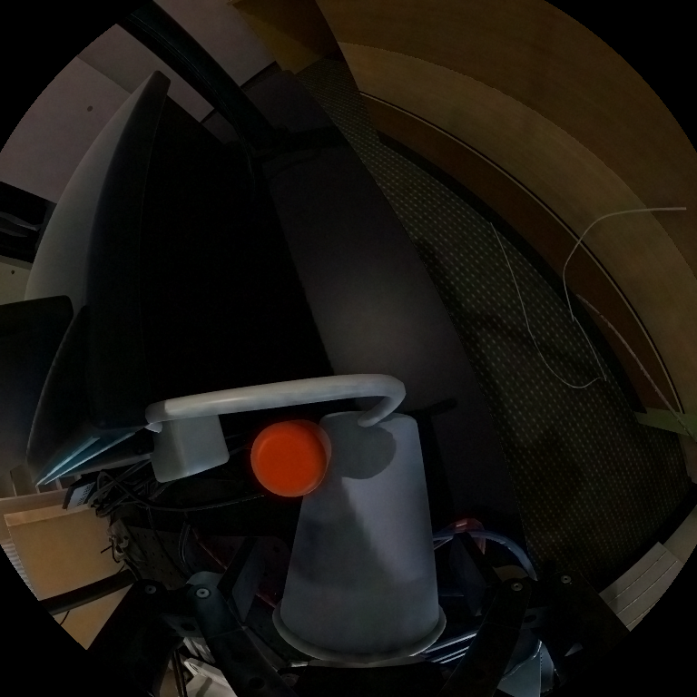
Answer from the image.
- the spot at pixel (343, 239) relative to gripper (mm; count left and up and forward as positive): (+8, +171, +63)
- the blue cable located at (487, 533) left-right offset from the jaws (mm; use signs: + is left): -78
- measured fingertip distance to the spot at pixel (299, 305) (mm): 149
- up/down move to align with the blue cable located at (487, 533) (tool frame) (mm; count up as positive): -16
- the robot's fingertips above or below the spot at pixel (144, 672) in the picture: above
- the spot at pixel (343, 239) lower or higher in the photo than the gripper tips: higher
